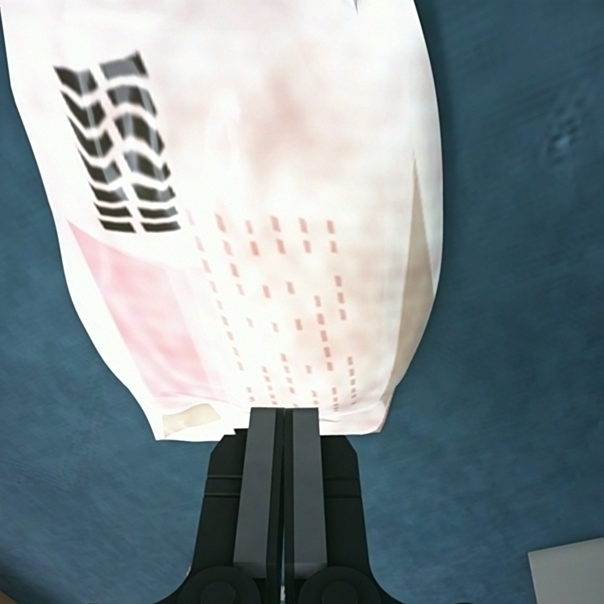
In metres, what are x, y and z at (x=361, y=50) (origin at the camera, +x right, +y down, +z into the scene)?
(0.014, -0.057, 0.156)

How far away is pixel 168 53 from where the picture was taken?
155 mm

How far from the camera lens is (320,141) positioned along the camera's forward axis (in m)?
0.16

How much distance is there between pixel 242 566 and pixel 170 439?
0.16 meters

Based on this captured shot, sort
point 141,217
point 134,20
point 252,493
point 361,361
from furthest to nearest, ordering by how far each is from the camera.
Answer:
point 361,361 > point 141,217 > point 134,20 > point 252,493

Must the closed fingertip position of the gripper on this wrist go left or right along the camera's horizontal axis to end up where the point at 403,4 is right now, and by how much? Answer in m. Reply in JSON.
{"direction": "right", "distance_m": 0.026}

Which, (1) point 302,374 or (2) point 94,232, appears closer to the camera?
(2) point 94,232

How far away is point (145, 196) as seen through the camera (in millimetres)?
168

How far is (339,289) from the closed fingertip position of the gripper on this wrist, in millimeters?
62

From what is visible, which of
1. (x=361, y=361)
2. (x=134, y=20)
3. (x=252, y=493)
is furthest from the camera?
(x=361, y=361)

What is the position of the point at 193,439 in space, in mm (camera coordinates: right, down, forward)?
(-41, 53, 261)

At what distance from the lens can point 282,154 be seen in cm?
16.2

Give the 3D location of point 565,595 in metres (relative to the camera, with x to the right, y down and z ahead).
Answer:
(0.109, 0.122, 0.284)

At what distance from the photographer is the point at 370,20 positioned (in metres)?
0.15

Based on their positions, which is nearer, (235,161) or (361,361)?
(235,161)

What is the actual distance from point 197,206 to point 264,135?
25 millimetres

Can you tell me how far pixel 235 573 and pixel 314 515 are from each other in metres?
0.02

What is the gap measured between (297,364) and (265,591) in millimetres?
98

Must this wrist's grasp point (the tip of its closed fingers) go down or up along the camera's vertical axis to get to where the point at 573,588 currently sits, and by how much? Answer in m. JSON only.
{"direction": "down", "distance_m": 0.087}

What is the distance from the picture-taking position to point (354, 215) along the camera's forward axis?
0.17 metres

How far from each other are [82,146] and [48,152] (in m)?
0.01

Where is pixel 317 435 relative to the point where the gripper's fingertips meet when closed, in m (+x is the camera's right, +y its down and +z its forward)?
(0.006, -0.007, -0.009)

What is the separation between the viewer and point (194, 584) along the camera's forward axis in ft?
0.33

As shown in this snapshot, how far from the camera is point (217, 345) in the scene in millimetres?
197

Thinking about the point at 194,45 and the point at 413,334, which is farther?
the point at 413,334

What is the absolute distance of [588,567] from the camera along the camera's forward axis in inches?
11.31

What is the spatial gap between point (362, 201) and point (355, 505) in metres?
0.08
